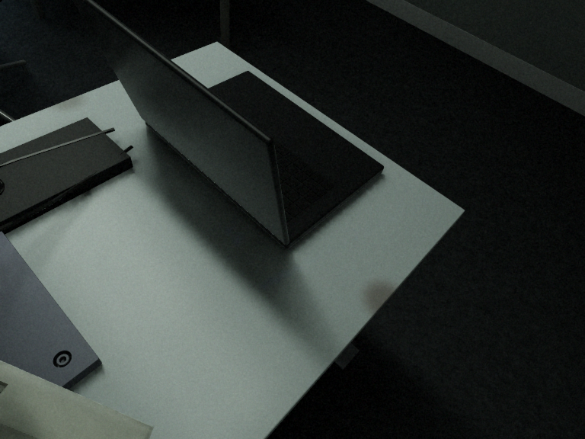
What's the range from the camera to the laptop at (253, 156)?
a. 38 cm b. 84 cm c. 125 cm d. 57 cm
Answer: a.
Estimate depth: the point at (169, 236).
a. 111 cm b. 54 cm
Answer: b.
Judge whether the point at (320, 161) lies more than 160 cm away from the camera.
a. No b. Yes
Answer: a.
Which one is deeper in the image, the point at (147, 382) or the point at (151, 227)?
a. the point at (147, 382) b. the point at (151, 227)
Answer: b.
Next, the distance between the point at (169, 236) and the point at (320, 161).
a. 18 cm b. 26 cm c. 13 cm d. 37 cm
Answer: b.
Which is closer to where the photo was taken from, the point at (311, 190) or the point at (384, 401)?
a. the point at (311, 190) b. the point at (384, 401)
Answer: a.
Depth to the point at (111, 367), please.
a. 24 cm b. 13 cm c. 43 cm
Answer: c.
